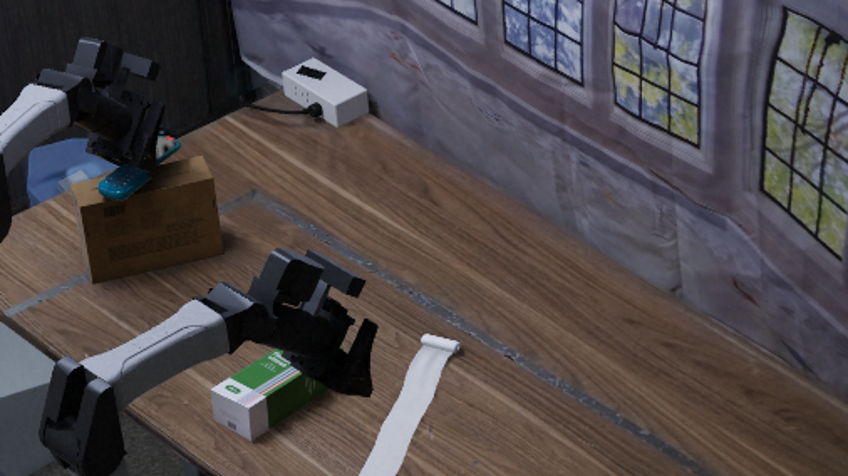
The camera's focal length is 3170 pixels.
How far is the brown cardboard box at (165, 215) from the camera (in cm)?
466.6
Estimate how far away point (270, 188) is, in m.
4.935
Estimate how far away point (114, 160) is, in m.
4.621
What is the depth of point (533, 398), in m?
4.496
